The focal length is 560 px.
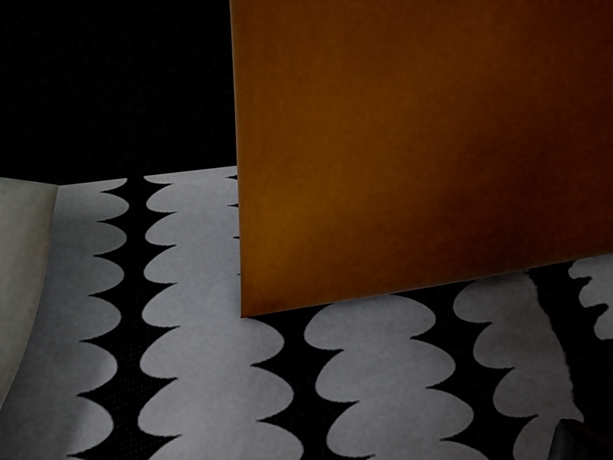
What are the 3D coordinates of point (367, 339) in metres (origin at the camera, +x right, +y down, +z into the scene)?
(0.026, 0.046, 0.237)

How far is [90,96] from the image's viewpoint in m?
0.27

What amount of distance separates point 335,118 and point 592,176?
8.6 cm

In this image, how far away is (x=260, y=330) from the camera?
9.43 inches

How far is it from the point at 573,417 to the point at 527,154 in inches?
4.47

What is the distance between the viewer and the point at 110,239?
0.925 ft

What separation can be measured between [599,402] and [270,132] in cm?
16.9

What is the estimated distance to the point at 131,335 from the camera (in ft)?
0.78

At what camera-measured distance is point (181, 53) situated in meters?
0.27

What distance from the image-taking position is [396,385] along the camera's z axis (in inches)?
8.75

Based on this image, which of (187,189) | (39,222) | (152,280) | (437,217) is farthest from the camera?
(187,189)

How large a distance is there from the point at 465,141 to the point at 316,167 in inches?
1.88

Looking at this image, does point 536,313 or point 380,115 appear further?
point 536,313

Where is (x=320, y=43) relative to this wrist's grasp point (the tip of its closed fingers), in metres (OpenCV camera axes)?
(0.010, -0.093, 0.069)

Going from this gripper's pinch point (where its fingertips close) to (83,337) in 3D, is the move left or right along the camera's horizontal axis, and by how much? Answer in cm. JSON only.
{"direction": "left", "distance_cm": 8.8}

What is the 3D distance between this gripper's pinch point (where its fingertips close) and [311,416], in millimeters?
121

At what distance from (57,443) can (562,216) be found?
0.642 feet

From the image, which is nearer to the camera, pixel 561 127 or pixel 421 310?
pixel 561 127

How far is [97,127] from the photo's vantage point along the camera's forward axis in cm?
28.4

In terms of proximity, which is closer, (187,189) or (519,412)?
(519,412)

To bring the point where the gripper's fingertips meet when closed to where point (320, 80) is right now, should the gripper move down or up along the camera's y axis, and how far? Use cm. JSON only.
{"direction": "up", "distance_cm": 8.4}

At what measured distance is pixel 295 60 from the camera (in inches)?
6.68

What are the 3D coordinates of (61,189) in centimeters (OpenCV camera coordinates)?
(-13.1, -2.2, 30.1)

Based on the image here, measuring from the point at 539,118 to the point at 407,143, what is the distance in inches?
1.54

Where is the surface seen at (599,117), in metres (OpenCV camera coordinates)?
(0.088, -0.034, 0.169)

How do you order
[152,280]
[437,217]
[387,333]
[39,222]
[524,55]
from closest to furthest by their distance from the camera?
[524,55] < [437,217] < [39,222] < [387,333] < [152,280]

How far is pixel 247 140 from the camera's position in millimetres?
195
